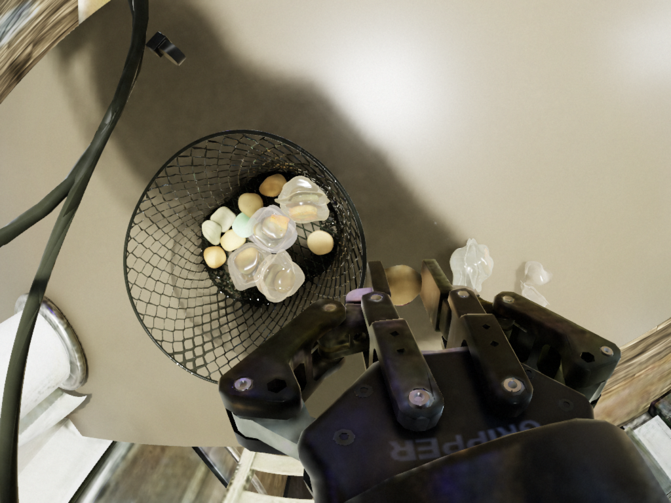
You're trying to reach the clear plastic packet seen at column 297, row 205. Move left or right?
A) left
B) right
A)
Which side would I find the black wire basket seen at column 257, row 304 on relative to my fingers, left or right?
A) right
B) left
B)
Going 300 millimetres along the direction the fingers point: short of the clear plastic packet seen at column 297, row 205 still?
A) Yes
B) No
B)
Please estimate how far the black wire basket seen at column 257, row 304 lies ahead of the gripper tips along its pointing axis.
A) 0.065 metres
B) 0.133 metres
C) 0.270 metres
B)
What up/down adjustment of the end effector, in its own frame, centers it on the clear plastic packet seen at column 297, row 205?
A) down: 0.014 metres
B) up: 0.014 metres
B)
